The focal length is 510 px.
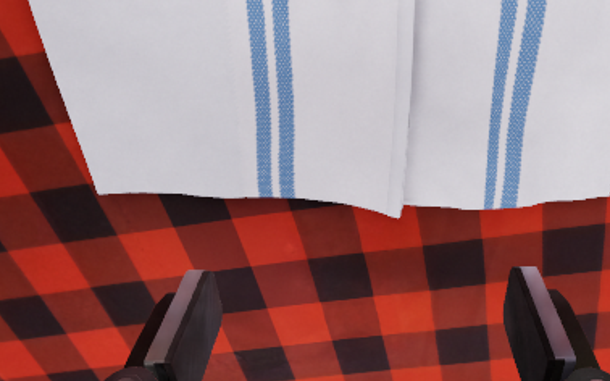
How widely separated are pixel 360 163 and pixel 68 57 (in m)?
0.162

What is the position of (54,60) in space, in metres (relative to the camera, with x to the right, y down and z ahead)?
(-0.129, -0.067, 0.290)

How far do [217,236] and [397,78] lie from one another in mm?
170

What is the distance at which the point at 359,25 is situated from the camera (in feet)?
0.804

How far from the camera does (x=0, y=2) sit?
29.3 cm

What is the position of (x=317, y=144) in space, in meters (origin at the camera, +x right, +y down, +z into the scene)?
(0.008, -0.025, 0.289)

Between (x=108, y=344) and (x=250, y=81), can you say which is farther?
(x=108, y=344)

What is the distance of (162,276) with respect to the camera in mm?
377

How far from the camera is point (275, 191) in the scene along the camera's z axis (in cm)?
31.4

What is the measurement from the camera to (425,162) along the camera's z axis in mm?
278

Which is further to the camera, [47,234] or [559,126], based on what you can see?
[47,234]

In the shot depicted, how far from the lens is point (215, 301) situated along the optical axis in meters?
0.151

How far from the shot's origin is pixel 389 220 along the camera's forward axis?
331 mm

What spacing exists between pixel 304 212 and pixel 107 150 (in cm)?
12.2

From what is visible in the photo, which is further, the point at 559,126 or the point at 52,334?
the point at 52,334

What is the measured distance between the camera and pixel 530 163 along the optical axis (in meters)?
0.281

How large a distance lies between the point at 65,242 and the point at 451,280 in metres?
0.269
